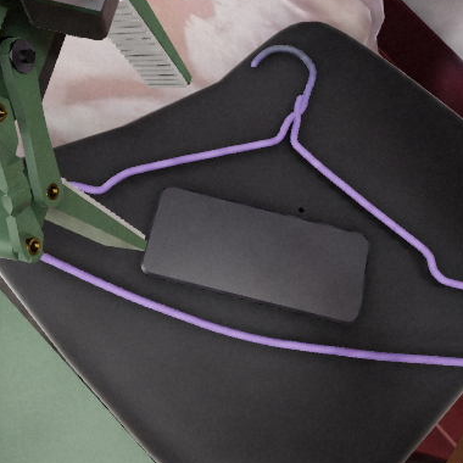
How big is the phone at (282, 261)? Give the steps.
Real size: about 16.2 cm
Edges: (149, 228), (365, 282)
Size in the image = sqrt((365 - 149)^2 + (282 - 228)^2) = 223 px
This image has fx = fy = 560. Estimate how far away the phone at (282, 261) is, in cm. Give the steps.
Depth = focal length * real size / size in the image = 560 * 16.2 / 223 = 40.7 cm
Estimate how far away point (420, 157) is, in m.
0.46
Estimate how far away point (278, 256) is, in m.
0.41
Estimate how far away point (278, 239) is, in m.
0.41
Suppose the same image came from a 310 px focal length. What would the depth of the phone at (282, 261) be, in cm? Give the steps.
Depth = focal length * real size / size in the image = 310 * 16.2 / 223 = 22.5 cm
